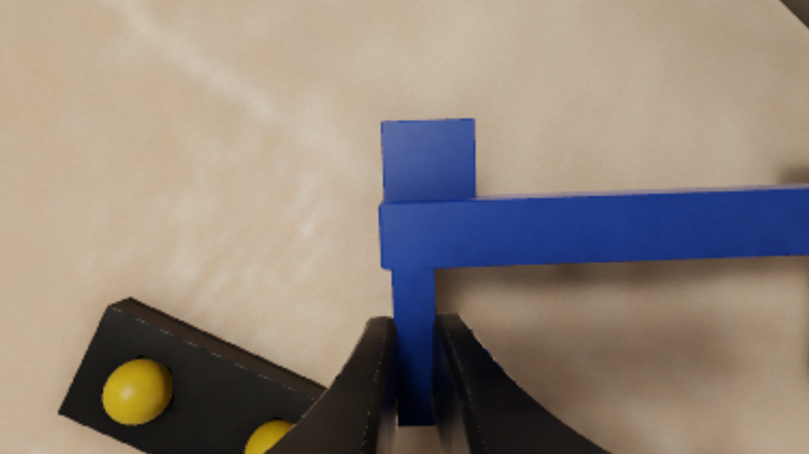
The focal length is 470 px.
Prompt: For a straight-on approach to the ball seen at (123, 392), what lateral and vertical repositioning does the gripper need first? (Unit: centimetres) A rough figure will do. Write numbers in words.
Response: left by eight centimetres; down by two centimetres

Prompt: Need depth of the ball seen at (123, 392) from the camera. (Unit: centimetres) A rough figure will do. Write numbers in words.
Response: thirteen centimetres

